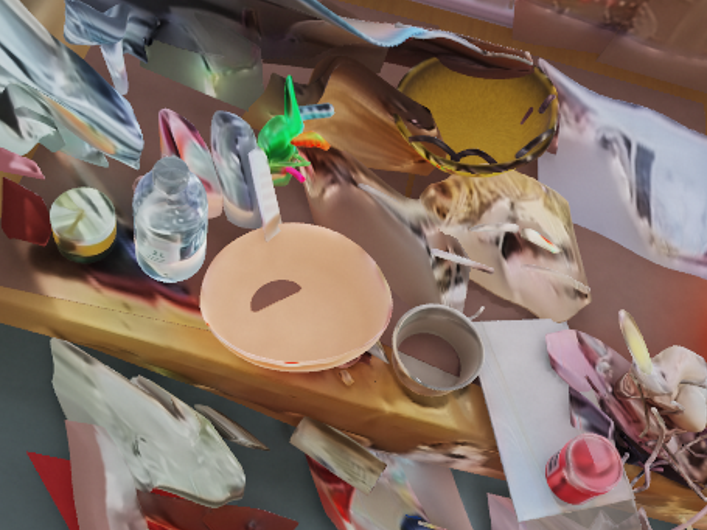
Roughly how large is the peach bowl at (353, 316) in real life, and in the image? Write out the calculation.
True size ≈ 20.5 cm
Edge pixels: (200, 296), (391, 296)
Apparent size = 391 - 200 = 191 px
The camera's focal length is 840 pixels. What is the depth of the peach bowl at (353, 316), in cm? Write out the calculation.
Depth = focal length × true size / apparent size = 840 × 20.5 / 191 = 90.2 cm
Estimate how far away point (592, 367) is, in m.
0.931
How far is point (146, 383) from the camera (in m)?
0.943
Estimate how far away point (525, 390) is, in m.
0.914
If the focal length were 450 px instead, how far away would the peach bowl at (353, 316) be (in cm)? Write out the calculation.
Depth = focal length × true size / apparent size = 450 × 20.5 / 191 = 48.3 cm
